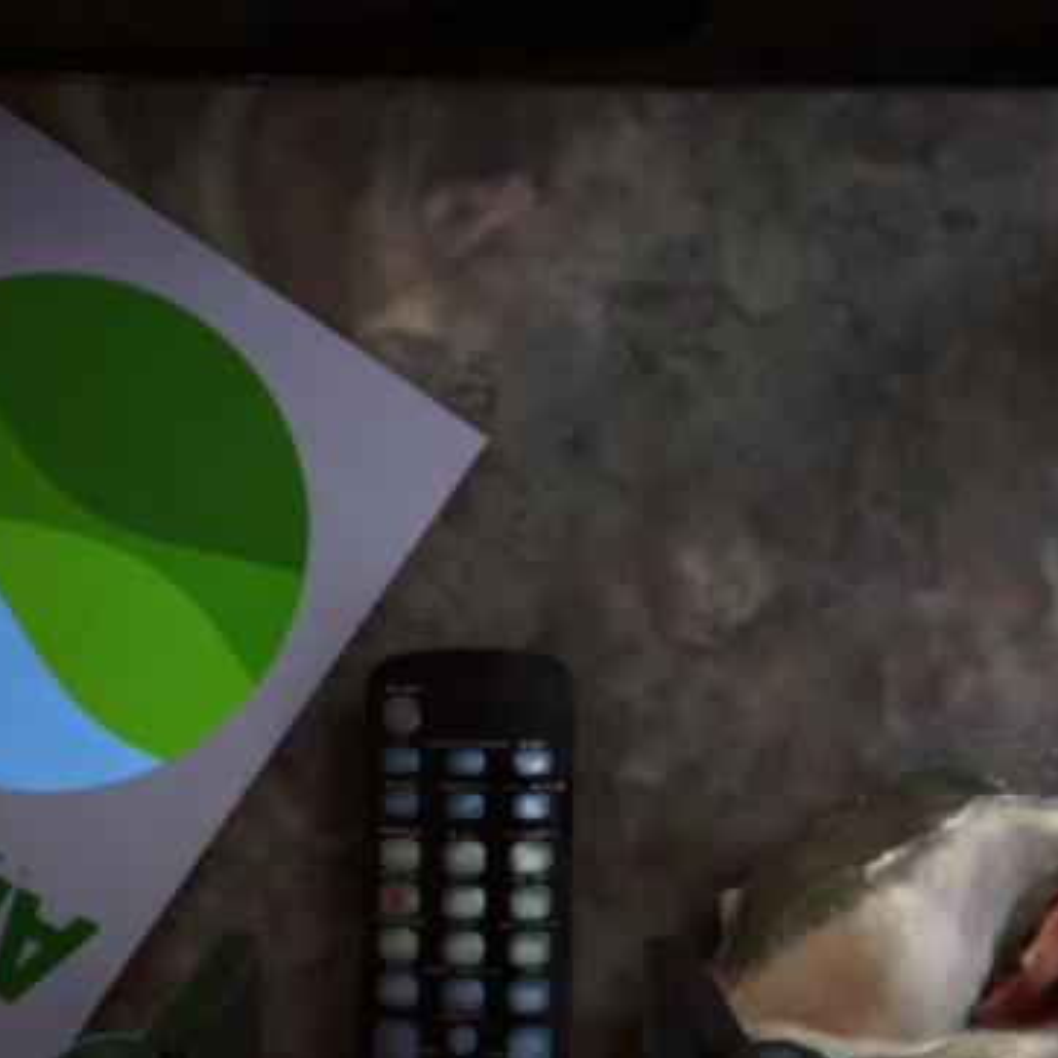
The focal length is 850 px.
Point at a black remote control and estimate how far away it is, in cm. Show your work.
Pixel: (492, 910)
Edges: (360, 883), (575, 885)
Span in pixels = √((575 − 360)² + (885 − 883)²) = 215 px
True span ≈ 4.7 cm
Depth = focal length × true span ÷ span in pixels = 850 × 4.7 ÷ 215 = 18.6 cm
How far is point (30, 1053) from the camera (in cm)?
20.5
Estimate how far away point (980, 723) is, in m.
0.214
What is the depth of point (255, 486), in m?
0.209
